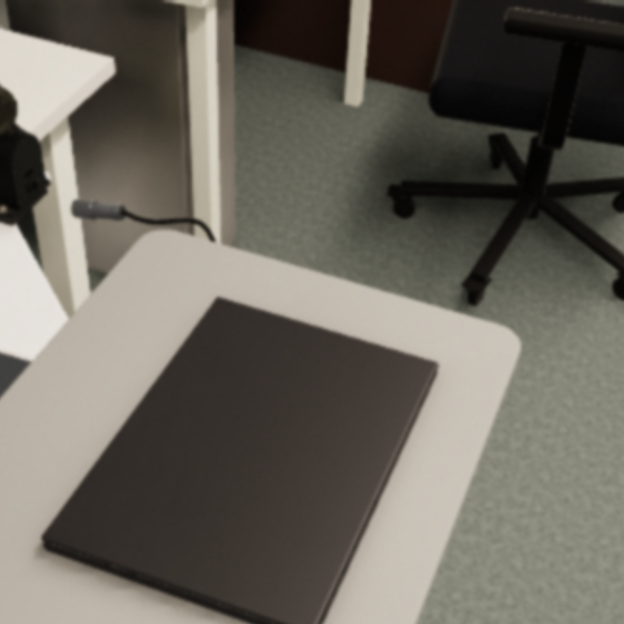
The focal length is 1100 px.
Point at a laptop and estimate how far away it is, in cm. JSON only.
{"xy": [229, 432], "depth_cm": 95.1}
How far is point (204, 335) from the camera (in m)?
1.037
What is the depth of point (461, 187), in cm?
252.6
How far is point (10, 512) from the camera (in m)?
0.895
